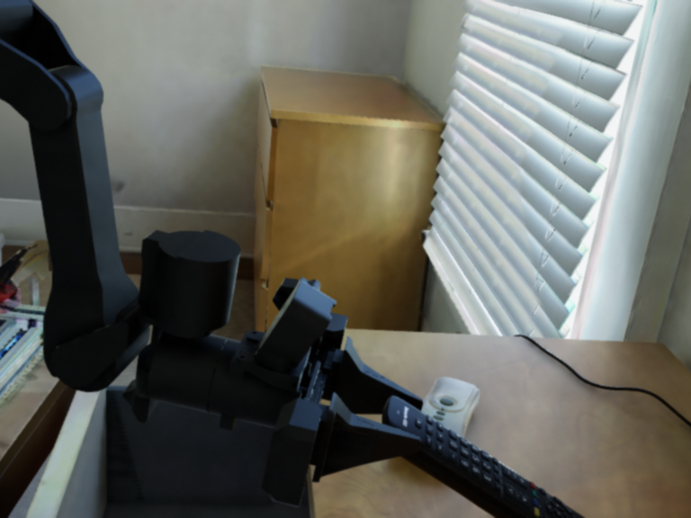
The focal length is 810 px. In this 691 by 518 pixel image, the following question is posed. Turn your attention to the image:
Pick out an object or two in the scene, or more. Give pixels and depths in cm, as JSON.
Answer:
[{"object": "furniture", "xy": [268, 124], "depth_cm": 226.2}]

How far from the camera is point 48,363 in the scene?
60.3 centimetres

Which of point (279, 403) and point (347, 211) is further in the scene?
point (347, 211)

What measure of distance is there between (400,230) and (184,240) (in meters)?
1.709

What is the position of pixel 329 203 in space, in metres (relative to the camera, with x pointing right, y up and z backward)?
(-0.043, 0.151, -2.215)

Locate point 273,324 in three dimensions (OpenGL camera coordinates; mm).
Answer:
(-53, -48, -601)

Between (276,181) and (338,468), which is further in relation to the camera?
(276,181)

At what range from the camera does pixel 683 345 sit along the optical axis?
103.7 centimetres

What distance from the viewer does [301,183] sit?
2185 mm

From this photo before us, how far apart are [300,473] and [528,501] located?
7.57 inches

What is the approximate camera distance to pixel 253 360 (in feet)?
1.918

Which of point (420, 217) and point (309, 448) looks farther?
point (420, 217)

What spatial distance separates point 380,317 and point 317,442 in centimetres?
181.2

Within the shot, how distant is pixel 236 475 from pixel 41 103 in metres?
0.595

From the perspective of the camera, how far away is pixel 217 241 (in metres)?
0.589

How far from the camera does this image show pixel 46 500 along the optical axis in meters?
0.721

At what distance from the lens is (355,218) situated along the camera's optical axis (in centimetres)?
224.0

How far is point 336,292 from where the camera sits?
91.11 inches
